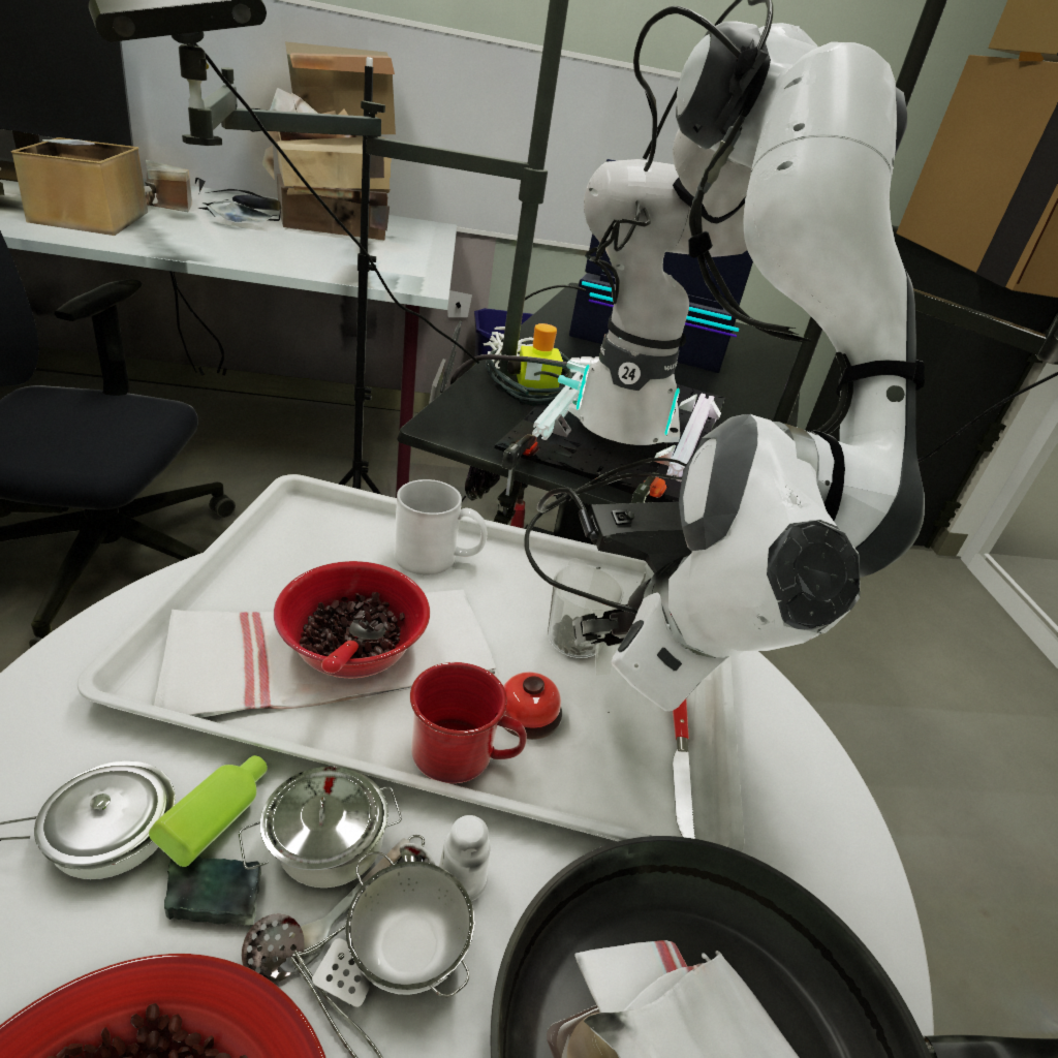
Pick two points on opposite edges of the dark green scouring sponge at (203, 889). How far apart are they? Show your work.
Actual size ≈ 6.9 cm
Edge pixels: (167, 885), (257, 895)
Size in the image = sqrt((257 - 167)^2 + (895 - 885)^2) = 91 px
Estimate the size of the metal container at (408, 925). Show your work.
Actual size ≈ 9.6 cm
Edge pixels: (403, 993), (415, 861)
Size in the image = sqrt((415 - 403)^2 + (993 - 861)^2) = 133 px
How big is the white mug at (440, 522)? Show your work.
Actual size ≈ 11.9 cm
Edge pixels: (438, 573), (443, 482)
Size in the image = sqrt((443 - 438)^2 + (573 - 482)^2) = 91 px
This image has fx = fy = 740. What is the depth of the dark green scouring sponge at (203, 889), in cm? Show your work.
Distance = focal length * actual size / size in the image = 740 * 6.9 / 91 = 56.1 cm
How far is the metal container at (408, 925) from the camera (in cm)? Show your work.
Distance = focal length * actual size / size in the image = 740 * 9.6 / 133 = 53.4 cm
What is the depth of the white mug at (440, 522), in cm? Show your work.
Distance = focal length * actual size / size in the image = 740 * 11.9 / 91 = 96.8 cm
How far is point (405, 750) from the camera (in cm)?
73.0
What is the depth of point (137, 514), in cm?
193.5
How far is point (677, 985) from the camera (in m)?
0.486
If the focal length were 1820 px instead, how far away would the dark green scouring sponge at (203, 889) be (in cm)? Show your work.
Distance = focal length * actual size / size in the image = 1820 * 6.9 / 91 = 138.0 cm
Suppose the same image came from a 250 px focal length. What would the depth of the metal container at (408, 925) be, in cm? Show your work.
Distance = focal length * actual size / size in the image = 250 * 9.6 / 133 = 18.0 cm
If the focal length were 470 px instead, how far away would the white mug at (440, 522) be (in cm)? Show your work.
Distance = focal length * actual size / size in the image = 470 * 11.9 / 91 = 61.5 cm
